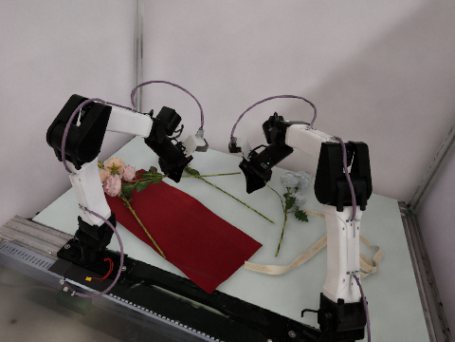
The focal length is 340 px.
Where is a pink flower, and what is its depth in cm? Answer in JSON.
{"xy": [111, 183], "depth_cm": 98.7}
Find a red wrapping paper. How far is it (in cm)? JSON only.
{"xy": [155, 205], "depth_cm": 113.1}
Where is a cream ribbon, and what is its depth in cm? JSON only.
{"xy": [268, 268], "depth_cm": 93.5}
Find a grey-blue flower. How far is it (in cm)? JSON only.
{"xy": [294, 199], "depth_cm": 115.0}
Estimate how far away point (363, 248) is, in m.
1.060
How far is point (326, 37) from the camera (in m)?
1.163
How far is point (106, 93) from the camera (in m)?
1.316
